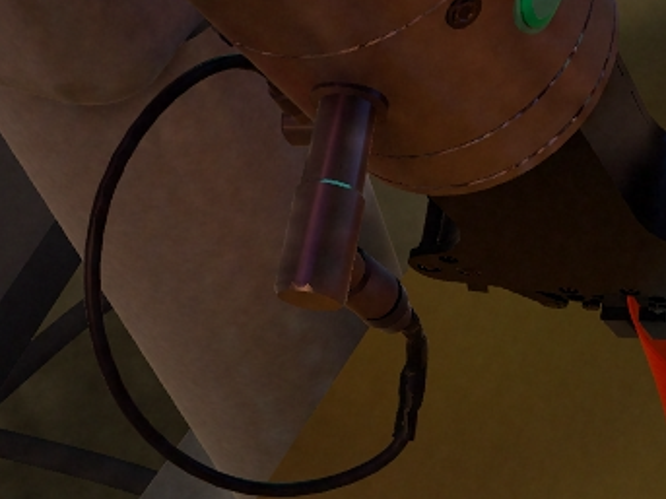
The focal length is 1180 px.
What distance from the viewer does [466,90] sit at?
0.176m

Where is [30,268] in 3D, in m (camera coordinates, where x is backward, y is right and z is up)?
(-1.082, -0.269, -0.017)

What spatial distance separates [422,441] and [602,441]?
81 millimetres

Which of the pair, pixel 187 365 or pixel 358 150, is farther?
pixel 187 365

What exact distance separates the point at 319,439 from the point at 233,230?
0.119m

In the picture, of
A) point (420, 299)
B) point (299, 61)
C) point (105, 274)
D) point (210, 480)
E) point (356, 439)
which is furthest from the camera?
point (105, 274)

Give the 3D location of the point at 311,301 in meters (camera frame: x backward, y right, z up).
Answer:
(-0.168, -0.003, -0.007)

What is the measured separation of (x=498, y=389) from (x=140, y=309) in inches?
8.52

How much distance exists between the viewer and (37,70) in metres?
0.500

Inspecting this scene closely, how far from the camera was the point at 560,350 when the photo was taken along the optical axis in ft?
1.779

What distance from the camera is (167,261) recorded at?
61.0cm

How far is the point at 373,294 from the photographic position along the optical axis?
0.177m

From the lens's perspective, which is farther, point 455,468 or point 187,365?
point 187,365

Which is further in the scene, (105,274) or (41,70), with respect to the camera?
(105,274)

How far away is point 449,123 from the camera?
0.182 meters

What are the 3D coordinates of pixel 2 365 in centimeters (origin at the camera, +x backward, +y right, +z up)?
(-105.9, -28.7, -10.2)

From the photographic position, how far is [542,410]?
52.3 centimetres

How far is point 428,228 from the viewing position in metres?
0.298

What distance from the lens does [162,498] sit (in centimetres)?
115.3

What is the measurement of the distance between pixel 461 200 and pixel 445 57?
0.085m

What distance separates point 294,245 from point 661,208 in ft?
0.376

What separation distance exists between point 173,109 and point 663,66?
0.281 metres

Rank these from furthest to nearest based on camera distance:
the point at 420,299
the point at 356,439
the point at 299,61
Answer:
the point at 420,299, the point at 356,439, the point at 299,61
